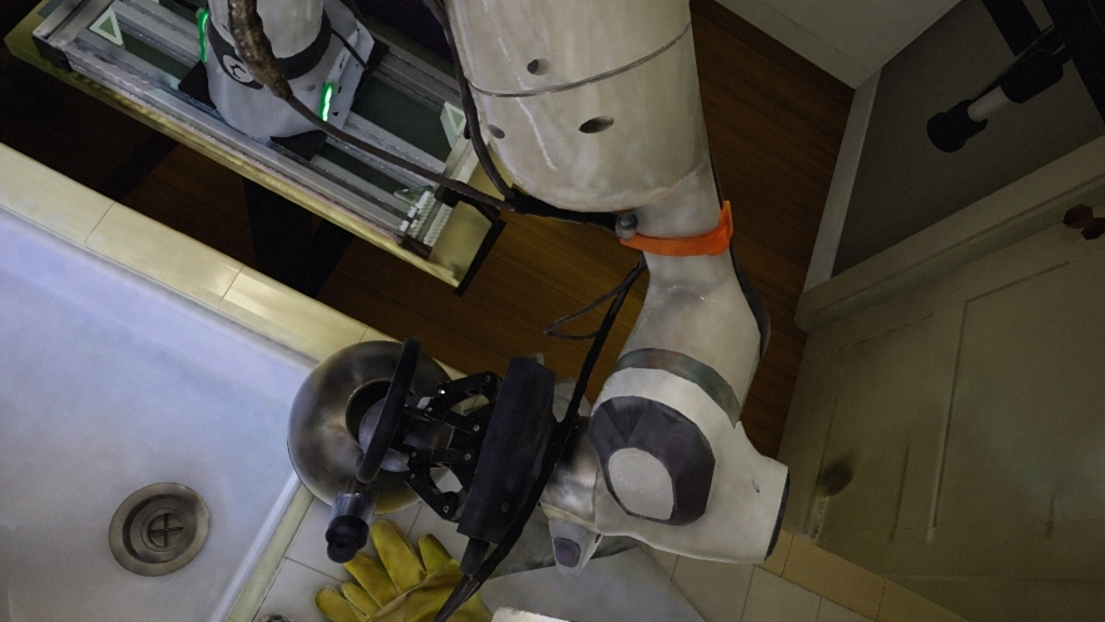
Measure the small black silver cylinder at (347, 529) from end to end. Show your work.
True span ≈ 6.7 cm
Opposite edges: (338, 563), (357, 493)
Span in pixels = √((357 − 338)² + (563 − 493)²) = 73 px
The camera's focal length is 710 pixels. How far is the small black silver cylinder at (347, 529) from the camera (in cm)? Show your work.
Depth = focal length × true span ÷ span in pixels = 710 × 6.7 ÷ 73 = 65.2 cm
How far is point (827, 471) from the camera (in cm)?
185.8
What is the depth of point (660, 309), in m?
0.515
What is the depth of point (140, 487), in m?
0.912
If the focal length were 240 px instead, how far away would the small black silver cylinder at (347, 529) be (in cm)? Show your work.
Depth = focal length × true span ÷ span in pixels = 240 × 6.7 ÷ 73 = 22.0 cm
